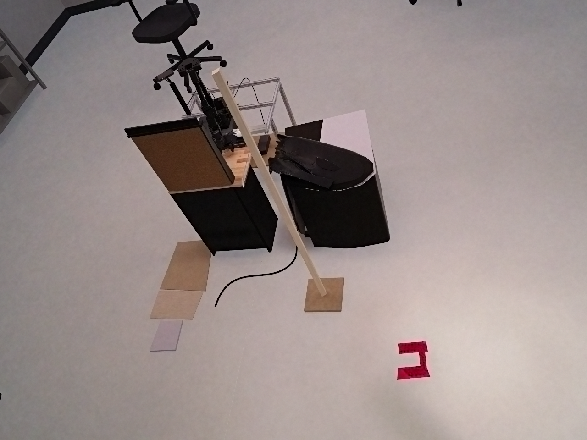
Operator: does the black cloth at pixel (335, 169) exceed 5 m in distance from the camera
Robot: nope
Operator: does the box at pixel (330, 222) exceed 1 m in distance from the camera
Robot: yep
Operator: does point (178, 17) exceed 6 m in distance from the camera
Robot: nope
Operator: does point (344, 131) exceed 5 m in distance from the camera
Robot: nope
